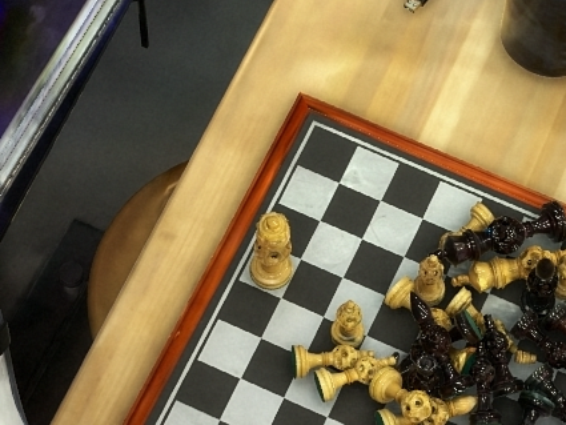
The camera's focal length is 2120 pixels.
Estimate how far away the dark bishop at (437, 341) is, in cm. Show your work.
Real size ≈ 8.4 cm
Opposite edges: (420, 297), (458, 392)
Size in pixels = √((458 - 420)² + (392 - 297)²) = 102 px
Depth = focal length × real size / size in pixels = 2120 × 8.4 / 102 = 174.6 cm
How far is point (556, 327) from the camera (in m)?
1.774
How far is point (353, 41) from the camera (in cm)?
193.3
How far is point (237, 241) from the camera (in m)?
1.813
